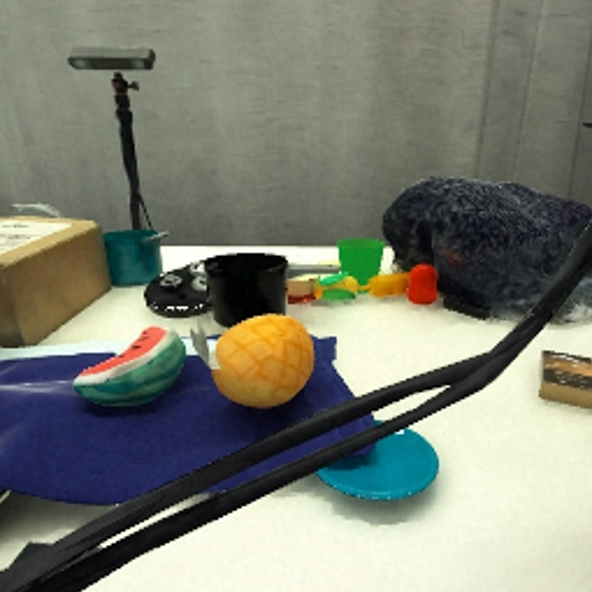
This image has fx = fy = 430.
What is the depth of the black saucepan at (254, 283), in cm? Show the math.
Real span ≈ 17.7 cm
Opposite edges: (209, 295), (337, 264)
Apparent span = √((337 - 209)² + (295 - 264)²) = 132 px
Distance = focal length × real span / apparent span = 430 × 17.7 / 132 = 57.7 cm
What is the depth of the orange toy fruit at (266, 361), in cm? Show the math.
Real span ≈ 9.2 cm
Opposite edges: (206, 366), (313, 358)
Apparent span = √((313 - 206)² + (366 - 358)²) = 107 px
Distance = focal length × real span / apparent span = 430 × 9.2 / 107 = 37.0 cm
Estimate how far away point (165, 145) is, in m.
1.173
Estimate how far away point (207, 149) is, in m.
1.165
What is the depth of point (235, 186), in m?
1.212
